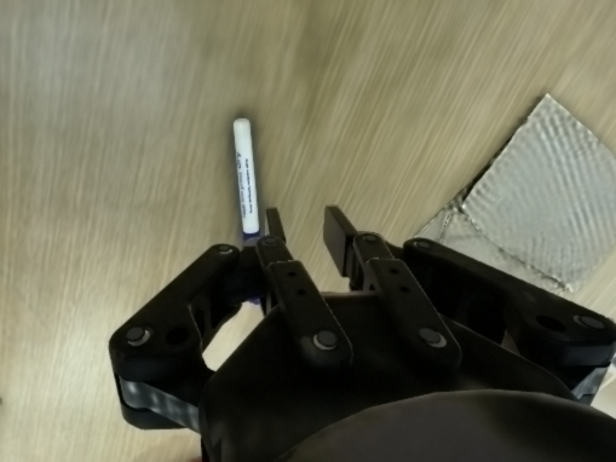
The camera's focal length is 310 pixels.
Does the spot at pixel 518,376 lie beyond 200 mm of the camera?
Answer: no
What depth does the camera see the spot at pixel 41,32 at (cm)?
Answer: approximately 12.6 cm
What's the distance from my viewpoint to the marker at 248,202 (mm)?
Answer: approximately 197 mm
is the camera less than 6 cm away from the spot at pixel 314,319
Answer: no
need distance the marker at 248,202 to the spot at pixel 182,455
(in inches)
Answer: approximately 10.9 in
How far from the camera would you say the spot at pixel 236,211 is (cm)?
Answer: approximately 21.0 cm
